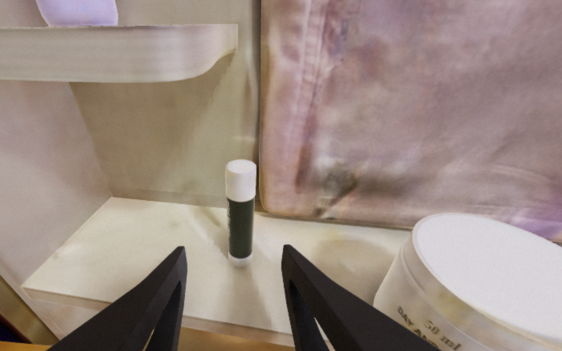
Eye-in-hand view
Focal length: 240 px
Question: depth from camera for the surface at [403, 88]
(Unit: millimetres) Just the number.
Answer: 139

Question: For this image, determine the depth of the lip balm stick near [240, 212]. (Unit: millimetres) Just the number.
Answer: 126

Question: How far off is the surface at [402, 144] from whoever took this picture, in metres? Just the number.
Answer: 0.158

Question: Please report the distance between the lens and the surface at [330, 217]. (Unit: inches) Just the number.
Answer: 7.4

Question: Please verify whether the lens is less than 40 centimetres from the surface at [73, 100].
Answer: yes

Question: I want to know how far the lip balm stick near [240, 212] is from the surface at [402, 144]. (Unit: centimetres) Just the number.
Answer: 9.9

